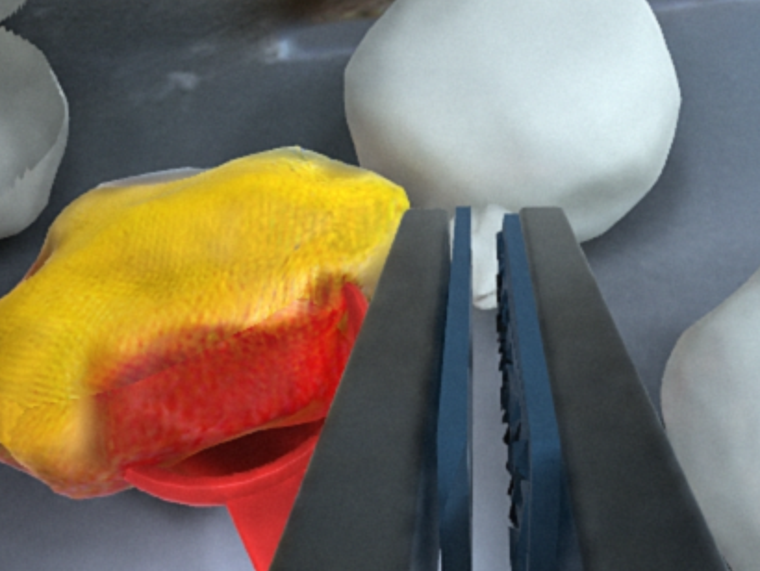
### how to center the jaws on the spot at 39,62? left or right, up or down, how much
Give it in inches.
4.8 inches to the left, then 0.6 inches up.

### How much more forward travel do the fingers need to be level with the spot at 39,62 in inches?
Roughly 4.5 inches.

### Lateral offset, tool tip to the spot at 217,380 in inches?
1.8 inches to the left.

### Along the gripper's pointing direction, how far is the fingertip plane from the spot at 217,380 in inches?
Roughly 0.4 inches.

